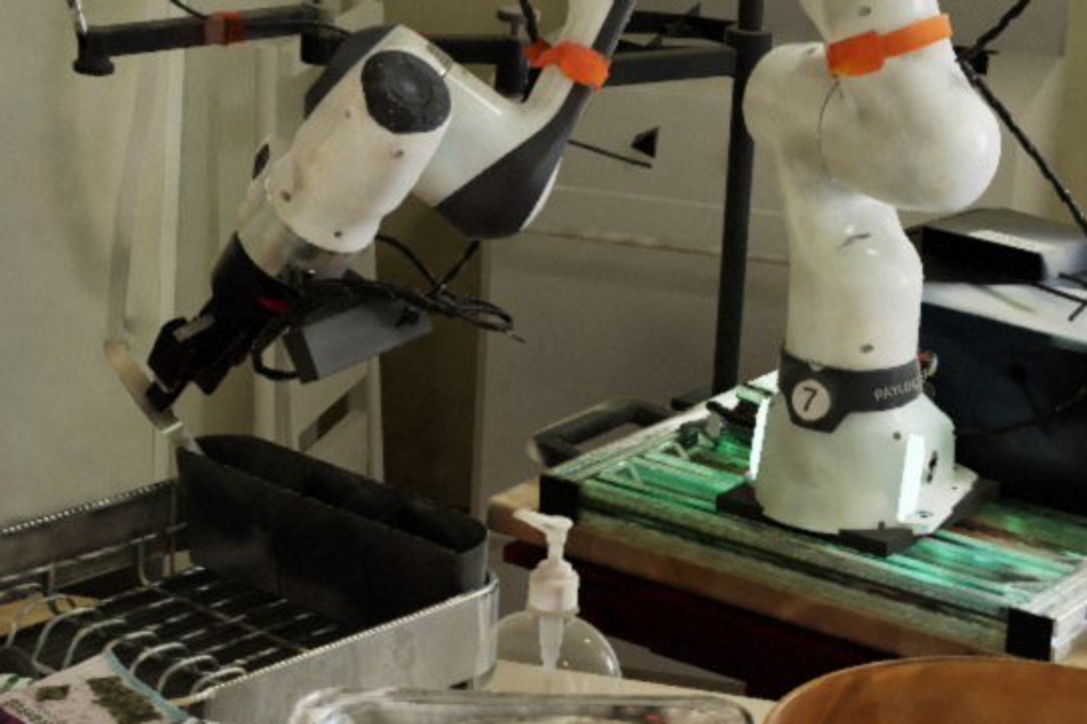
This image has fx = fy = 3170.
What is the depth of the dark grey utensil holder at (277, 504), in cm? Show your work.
Real size: about 10.9 cm
Edge pixels: (297, 603), (346, 469)
Apparent size = sqrt((346 - 297)^2 + (603 - 469)^2) = 143 px
Distance = focal length * real size / apparent size = 3170 * 10.9 / 143 = 241.6 cm
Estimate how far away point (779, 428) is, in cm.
267.2
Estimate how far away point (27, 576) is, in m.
2.33
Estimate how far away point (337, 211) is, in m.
2.23
